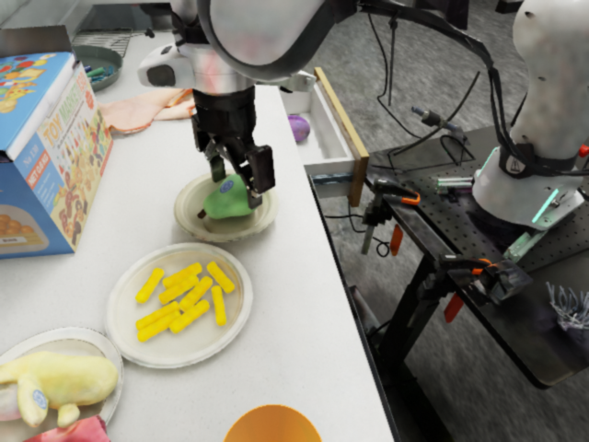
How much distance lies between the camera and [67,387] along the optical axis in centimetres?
33.5

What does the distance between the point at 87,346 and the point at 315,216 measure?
1.160 ft

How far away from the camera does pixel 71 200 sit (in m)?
0.52

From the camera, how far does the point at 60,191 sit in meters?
0.49

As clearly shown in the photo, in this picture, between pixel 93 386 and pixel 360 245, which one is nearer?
pixel 93 386

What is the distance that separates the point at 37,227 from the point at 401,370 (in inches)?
44.56

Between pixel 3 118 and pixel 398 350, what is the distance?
1.09m

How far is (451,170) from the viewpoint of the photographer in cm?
87.7

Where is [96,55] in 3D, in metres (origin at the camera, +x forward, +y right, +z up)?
(0.963, -0.533, 0.444)

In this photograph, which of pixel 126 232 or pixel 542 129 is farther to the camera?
pixel 542 129

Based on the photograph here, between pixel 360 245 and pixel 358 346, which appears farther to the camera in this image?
pixel 360 245

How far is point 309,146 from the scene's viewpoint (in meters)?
1.00

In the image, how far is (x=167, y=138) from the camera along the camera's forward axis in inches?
28.57

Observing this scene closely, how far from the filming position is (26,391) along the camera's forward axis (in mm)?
321

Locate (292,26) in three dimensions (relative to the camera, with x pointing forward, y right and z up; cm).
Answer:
(24.5, -0.2, 13.3)

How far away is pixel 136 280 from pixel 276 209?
0.713 ft

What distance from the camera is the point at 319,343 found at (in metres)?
0.43
